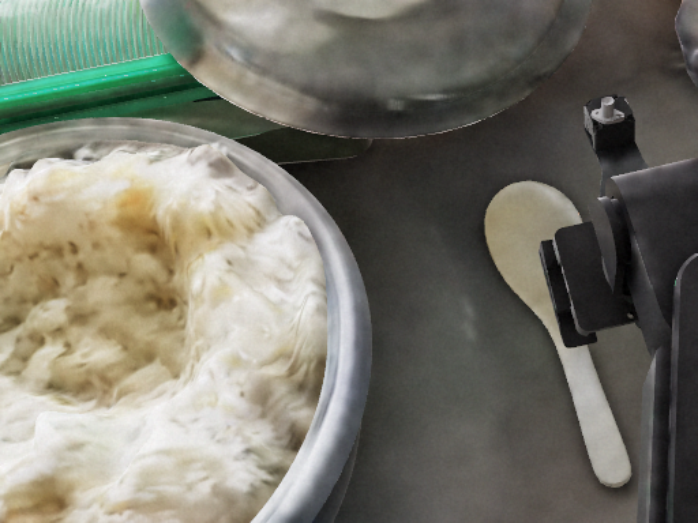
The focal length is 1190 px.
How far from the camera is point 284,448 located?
29.22 inches

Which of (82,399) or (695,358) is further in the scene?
(82,399)

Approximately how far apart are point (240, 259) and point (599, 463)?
0.288 meters

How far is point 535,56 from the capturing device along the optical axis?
2.929 feet

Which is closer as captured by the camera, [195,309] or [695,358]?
[695,358]

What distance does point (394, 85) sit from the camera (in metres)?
0.854

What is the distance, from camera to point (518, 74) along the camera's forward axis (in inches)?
34.76

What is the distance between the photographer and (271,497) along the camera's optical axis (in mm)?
700

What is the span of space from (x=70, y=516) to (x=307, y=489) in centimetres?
14.1

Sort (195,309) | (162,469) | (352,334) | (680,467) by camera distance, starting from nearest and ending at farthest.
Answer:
(680,467)
(162,469)
(352,334)
(195,309)

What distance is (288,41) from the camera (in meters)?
0.861

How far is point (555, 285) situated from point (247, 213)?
0.752 feet

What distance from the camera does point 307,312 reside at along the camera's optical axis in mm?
764

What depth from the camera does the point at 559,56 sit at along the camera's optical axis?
0.893m

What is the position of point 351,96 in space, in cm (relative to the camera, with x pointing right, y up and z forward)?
(0.1, 11.8, 85.3)

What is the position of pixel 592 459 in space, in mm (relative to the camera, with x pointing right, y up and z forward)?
(170, -139, 836)

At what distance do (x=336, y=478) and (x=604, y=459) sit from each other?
22.2 cm
